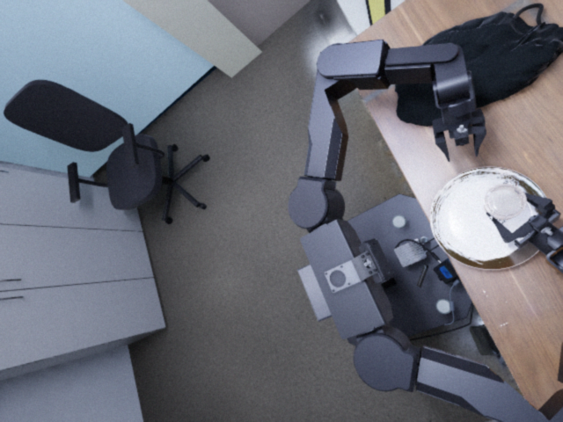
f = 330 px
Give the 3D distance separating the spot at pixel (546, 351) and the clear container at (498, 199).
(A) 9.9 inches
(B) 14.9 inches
(B)
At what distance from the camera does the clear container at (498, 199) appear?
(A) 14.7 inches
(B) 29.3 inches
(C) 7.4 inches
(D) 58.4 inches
(B)
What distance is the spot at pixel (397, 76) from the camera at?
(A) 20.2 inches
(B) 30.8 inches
(B)
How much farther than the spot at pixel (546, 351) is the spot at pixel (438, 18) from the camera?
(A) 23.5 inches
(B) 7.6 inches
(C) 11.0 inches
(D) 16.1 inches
(B)
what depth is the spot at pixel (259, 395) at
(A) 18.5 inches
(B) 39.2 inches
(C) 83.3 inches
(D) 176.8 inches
(C)
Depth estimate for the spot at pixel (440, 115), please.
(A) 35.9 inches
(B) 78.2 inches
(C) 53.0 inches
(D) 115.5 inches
(A)
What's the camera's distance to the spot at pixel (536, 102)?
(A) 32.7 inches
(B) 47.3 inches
(A)
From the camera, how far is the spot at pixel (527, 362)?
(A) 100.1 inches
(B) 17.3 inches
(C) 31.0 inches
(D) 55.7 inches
(C)
